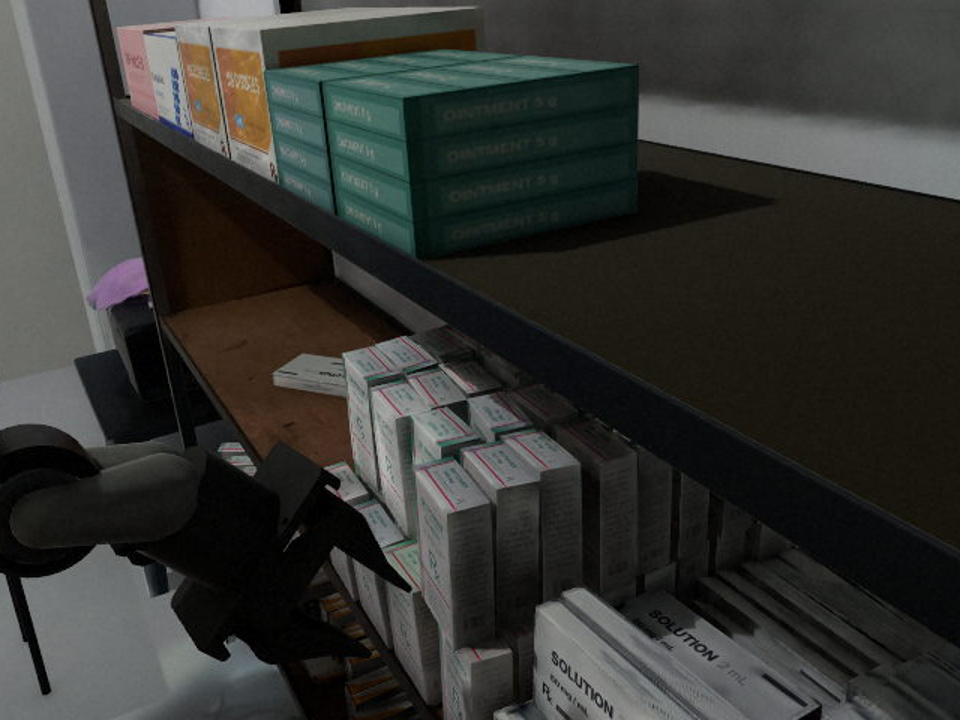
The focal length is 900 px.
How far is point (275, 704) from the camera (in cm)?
170.0
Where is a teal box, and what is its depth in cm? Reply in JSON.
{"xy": [501, 173], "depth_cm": 52.7}
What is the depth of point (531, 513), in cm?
58.8
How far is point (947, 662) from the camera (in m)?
0.556
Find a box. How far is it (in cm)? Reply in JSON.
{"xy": [752, 570], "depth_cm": 70.7}
